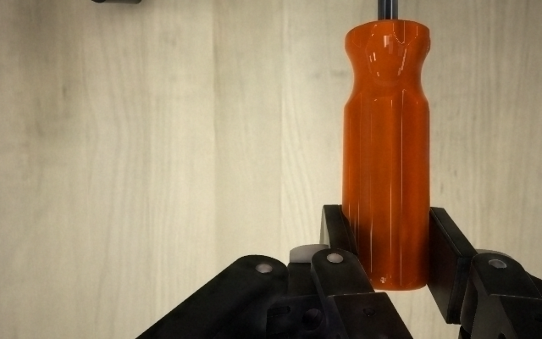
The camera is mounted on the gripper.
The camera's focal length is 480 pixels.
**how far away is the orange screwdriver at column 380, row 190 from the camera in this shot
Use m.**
Roughly 0.148 metres

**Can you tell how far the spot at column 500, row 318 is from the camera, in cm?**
Roughly 10.0 centimetres

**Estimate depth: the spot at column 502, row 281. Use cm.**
Roughly 11.4 centimetres

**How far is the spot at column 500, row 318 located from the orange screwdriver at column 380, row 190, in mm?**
Roughly 56 millimetres

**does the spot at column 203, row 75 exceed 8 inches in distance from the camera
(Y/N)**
Y

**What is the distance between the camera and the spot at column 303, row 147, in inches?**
Roughly 11.9 inches

